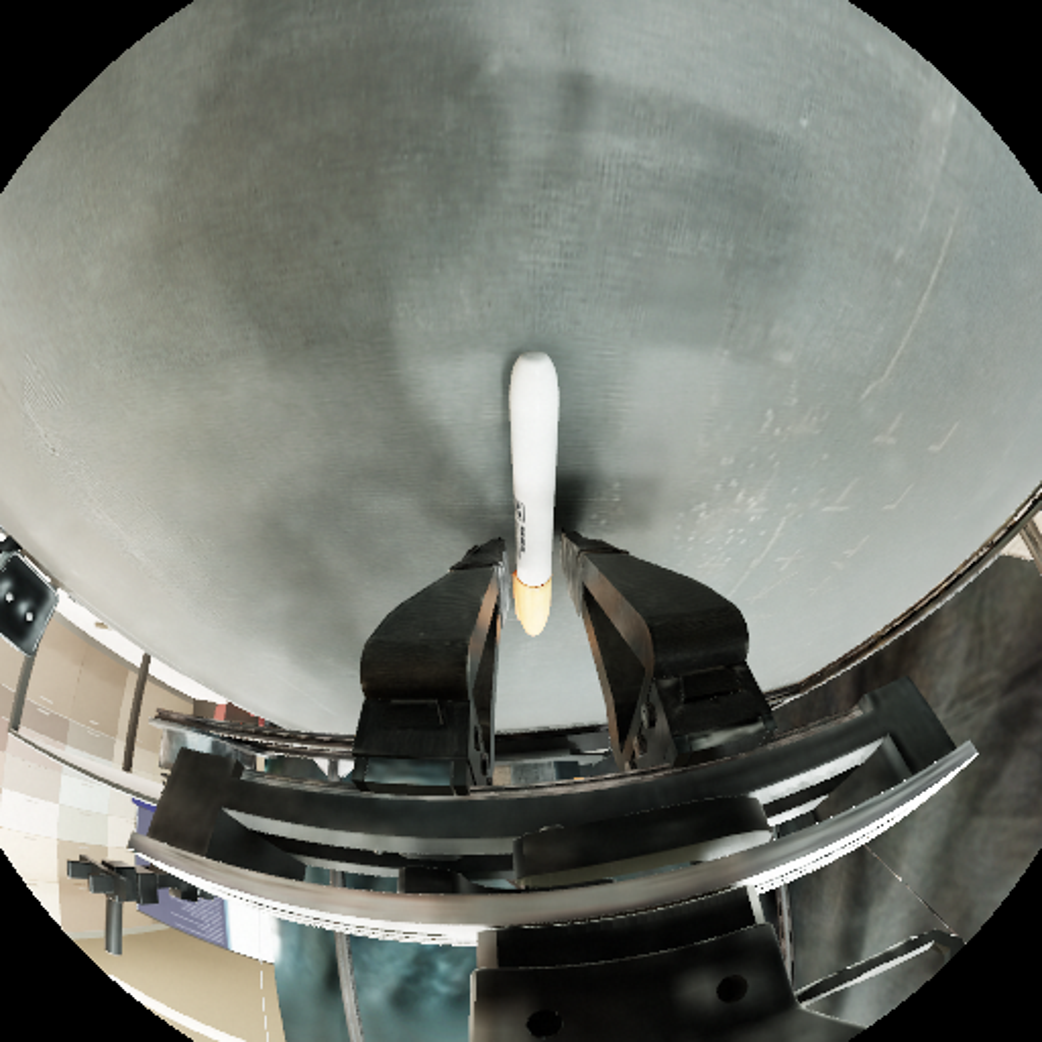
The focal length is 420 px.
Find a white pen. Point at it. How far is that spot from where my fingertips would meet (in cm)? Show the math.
Where the fingertips would meet: at (533, 541), depth ≈ 14.8 cm
White pen: at (538, 428), depth ≈ 9.4 cm
Forward = object depth − fingertip depth = 9.4 − 14.8 = -5.4 cm
Right of the fingertips ≈ 0.0 cm
Down from the fingertips ≈ -2.8 cm
Total distance = √(forward² + right² + down²) = √((-5.4)² + 0.0² + (-2.8)²) = 6.1 cm
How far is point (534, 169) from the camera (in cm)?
5.8
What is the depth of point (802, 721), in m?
0.526
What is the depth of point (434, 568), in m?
0.159
